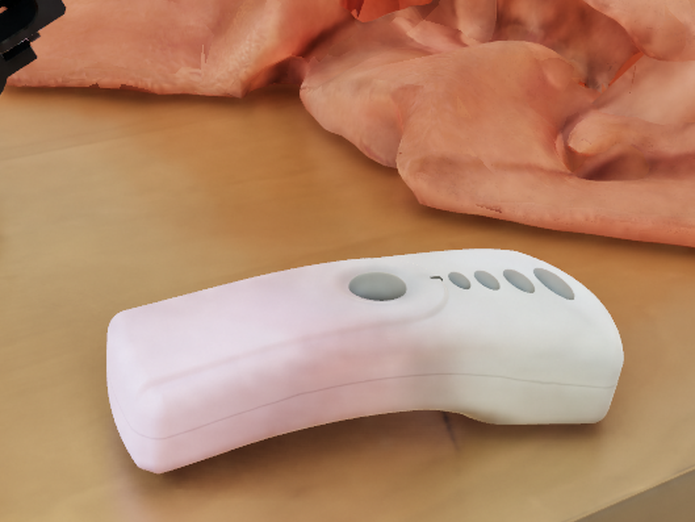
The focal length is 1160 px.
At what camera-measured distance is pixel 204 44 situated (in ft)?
1.68

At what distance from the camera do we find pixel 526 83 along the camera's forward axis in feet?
1.47

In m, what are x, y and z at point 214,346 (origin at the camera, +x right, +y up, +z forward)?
(-0.031, -0.020, 0.273)

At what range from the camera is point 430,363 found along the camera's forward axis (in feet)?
0.94

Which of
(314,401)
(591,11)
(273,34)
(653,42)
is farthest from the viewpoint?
(273,34)

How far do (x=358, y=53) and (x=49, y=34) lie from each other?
13.9cm

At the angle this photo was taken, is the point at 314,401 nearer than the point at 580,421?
Yes

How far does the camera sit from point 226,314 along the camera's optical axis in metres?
0.28

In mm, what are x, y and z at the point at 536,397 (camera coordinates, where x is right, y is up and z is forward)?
(48, -35, 299)

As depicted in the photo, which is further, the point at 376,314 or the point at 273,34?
the point at 273,34

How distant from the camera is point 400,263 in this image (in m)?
0.31

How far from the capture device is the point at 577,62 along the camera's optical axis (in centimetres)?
46.4

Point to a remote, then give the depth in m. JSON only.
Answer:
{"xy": [256, 353], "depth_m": 0.272}

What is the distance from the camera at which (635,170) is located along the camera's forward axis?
428 millimetres

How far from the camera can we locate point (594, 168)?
1.417 feet

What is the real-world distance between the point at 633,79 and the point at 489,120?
0.06 meters

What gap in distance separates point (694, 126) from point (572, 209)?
60mm

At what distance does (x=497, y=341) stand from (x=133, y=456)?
0.09 meters
